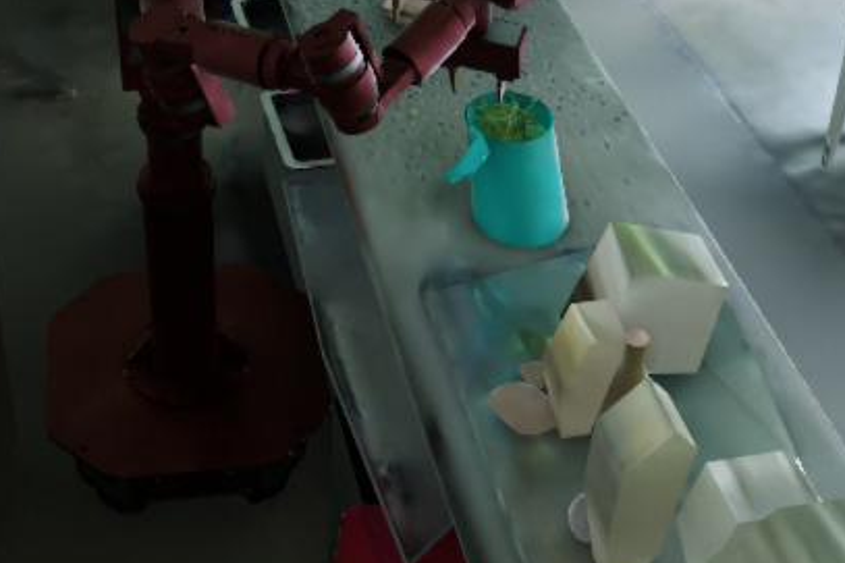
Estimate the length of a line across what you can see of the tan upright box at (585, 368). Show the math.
Real span: about 9.1 cm
Opposite edges: (544, 352), (612, 379)
Span in the image = sqrt((612 - 544)^2 + (379 - 352)^2) = 73 px
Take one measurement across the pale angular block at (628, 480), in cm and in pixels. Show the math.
Real span: about 10.6 cm
Opposite edges: (587, 465), (678, 499)
Span in the image = sqrt((678 - 587)^2 + (499 - 465)^2) = 97 px
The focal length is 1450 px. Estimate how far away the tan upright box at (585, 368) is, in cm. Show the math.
Distance from the camera = focal length * real span / span in the image = 1450 * 9.1 / 73 = 180.8 cm
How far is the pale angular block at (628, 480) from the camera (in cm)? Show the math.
Distance from the camera = focal length * real span / span in the image = 1450 * 10.6 / 97 = 158.5 cm
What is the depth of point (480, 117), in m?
2.255
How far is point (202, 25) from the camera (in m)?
1.952
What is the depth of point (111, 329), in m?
3.025
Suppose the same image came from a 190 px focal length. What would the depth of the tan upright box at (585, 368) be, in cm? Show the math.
Distance from the camera = focal length * real span / span in the image = 190 * 9.1 / 73 = 23.7 cm
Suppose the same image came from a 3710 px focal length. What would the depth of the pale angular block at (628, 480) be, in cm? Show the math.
Distance from the camera = focal length * real span / span in the image = 3710 * 10.6 / 97 = 405.4 cm
